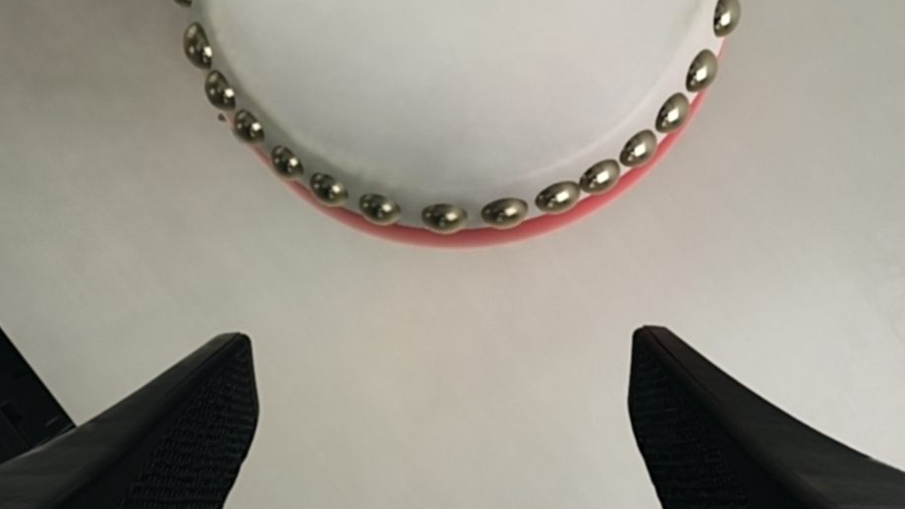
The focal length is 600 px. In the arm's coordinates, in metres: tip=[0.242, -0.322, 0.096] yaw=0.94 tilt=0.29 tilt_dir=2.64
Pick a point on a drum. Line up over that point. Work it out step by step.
Drum: at (533, 20)
Spot straight below the gripper: (460, 283)
Error right in the picture ~ 0.018 m
Error up in the picture ~ 0.072 m
Picture right, in the arm's axes = (cos(yaw), sin(yaw)) = (cos(0.94), sin(0.94)) = (0.590, 0.808)
Picture up, in the arm's axes = (-sin(yaw), cos(yaw)) = (-0.808, 0.590)
Move = error right * picture right + error up * picture up = 0.018 * (0.590, 0.808) + 0.072 * (-0.808, 0.590) = (-0.048, 0.057) m
New position = tip + move = (0.242, -0.322) + (-0.048, 0.057) = (0.194, -0.265) m
Distance to move = sqrt((-0.048)**2 + 0.057**2) = 0.075 m
Lined up to begin with (within 0.02 m)? 0.075 >= 0.02, so no
